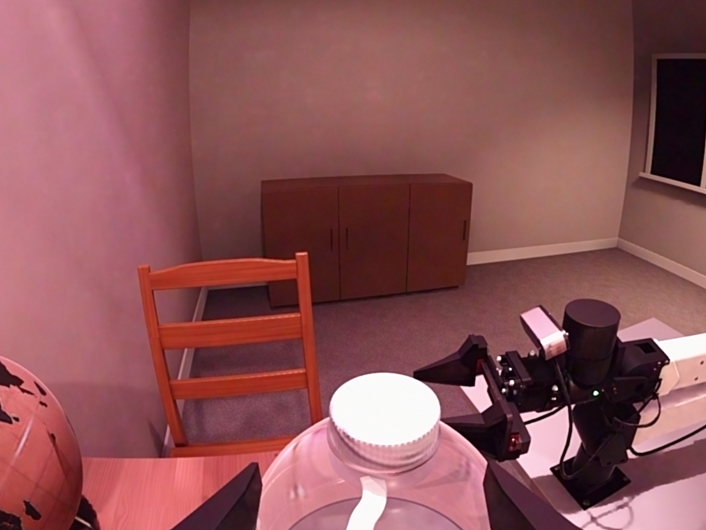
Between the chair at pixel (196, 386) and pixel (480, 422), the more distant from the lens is the chair at pixel (196, 386).
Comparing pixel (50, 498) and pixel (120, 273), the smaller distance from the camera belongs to pixel (50, 498).
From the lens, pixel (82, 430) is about 71.7 cm away.
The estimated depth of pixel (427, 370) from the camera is 42.7 cm.
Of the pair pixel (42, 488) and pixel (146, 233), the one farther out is pixel (146, 233).
